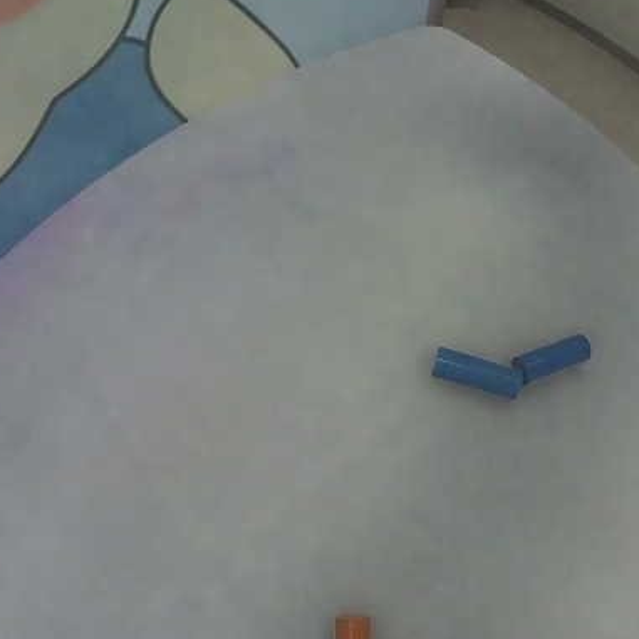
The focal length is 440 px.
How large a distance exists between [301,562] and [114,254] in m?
0.200

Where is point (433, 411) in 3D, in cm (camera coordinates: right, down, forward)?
(5.1, 4.0, 18.7)

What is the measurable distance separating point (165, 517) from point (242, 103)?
0.282m

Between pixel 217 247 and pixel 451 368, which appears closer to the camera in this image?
pixel 451 368

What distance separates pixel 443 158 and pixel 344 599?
0.253m

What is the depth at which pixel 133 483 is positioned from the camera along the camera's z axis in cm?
18.0

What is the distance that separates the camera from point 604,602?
13.8 centimetres

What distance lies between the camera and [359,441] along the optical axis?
0.183 meters

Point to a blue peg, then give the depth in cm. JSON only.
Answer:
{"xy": [480, 376], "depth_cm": 18.0}

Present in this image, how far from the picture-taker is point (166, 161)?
278 mm

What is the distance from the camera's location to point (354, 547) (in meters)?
0.162

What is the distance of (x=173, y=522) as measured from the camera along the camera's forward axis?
171 millimetres

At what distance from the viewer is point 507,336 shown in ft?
0.663

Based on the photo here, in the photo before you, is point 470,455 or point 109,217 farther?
point 109,217

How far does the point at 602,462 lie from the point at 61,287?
12.27 inches

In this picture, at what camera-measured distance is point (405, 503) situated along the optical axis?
0.555 ft

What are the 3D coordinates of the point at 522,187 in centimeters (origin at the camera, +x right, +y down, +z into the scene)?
(12.4, -8.8, 24.9)

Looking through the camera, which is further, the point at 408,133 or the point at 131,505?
the point at 408,133
